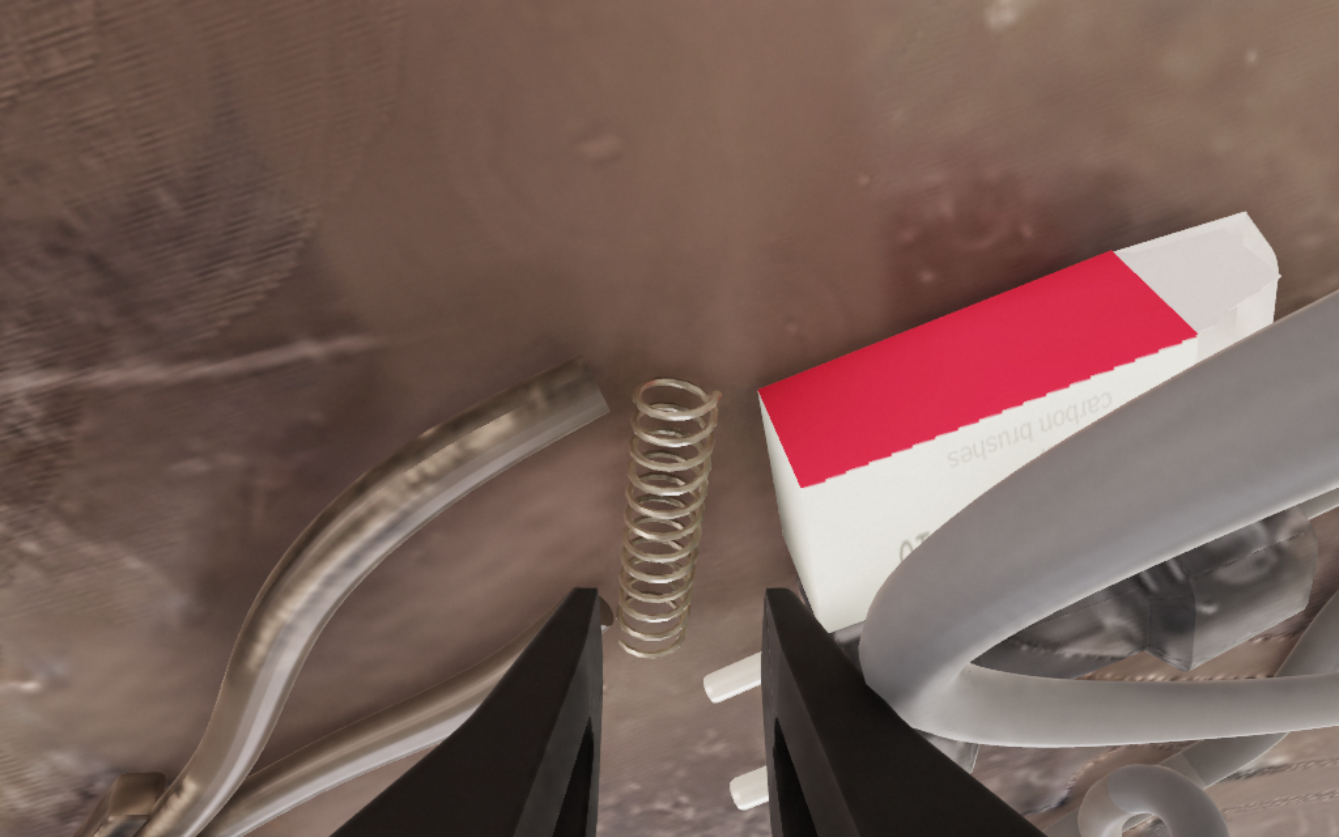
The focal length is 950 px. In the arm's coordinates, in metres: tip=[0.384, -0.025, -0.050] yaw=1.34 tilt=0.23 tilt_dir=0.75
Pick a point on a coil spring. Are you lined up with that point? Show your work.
Coil spring: pixel (688, 570)
Where the gripper would land: (647, 495)
Gap right in the image ≈ 0.004 m
Gap up in the image ≈ -0.005 m
Image right, in the arm's axes = (cos(yaw), sin(yaw)) = (cos(1.34), sin(1.34)) = (0.229, 0.973)
Image up, in the arm's axes = (-sin(yaw), cos(yaw)) = (-0.973, 0.229)
Move = gap right * image right + gap up * image up = 0.004 * (0.229, 0.973) + (-0.005) * (-0.973, 0.229) = (0.006, 0.003) m
New position = tip + move = (0.384, -0.025) + (0.006, 0.003) = (0.390, -0.022) m
Distance to move = sqrt(0.006^2 + 0.003^2) = 0.007 m
Lined up (within 0.02 m)? 0.007 < 0.02, so yes
